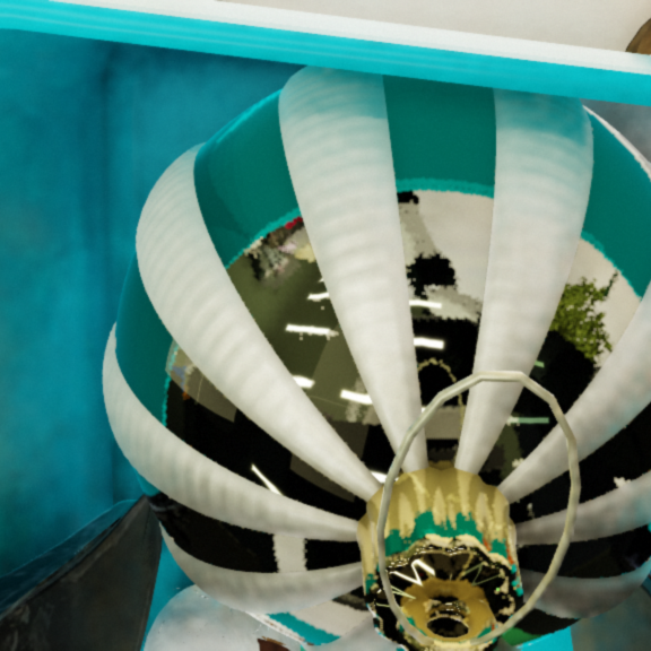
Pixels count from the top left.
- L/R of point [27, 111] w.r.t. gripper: left
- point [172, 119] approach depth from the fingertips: 30 millimeters
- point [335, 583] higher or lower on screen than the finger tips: lower
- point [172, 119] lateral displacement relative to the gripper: left 28 millimeters
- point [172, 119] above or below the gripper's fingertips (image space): above
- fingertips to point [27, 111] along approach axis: 12 millimeters
